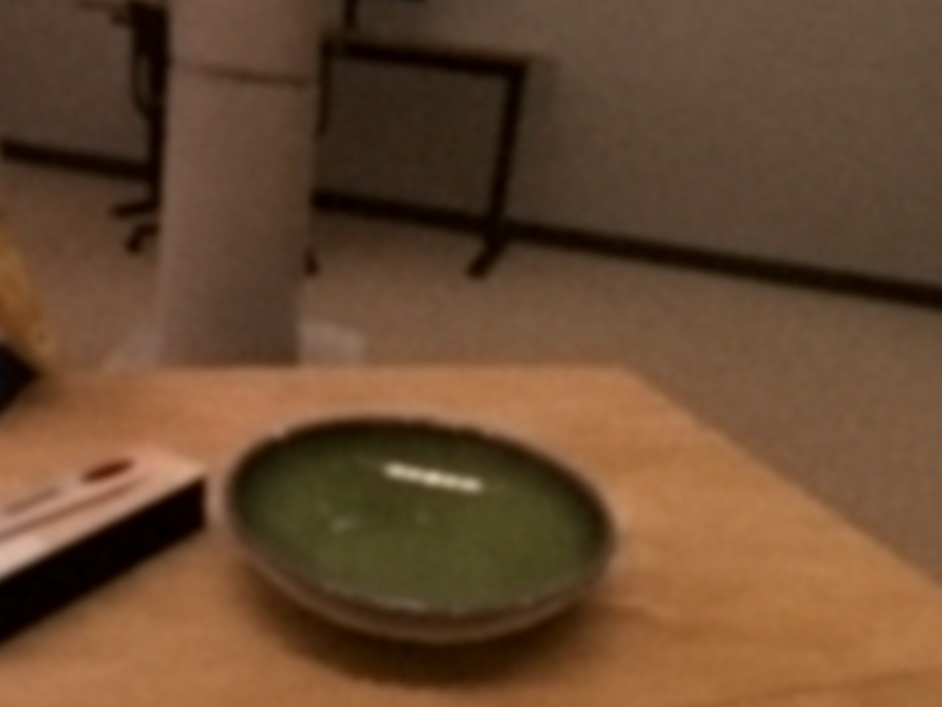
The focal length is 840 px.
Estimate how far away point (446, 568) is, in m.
0.469
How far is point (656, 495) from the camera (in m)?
0.597
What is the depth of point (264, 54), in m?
0.840
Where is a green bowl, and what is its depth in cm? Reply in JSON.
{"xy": [306, 495], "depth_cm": 50.0}
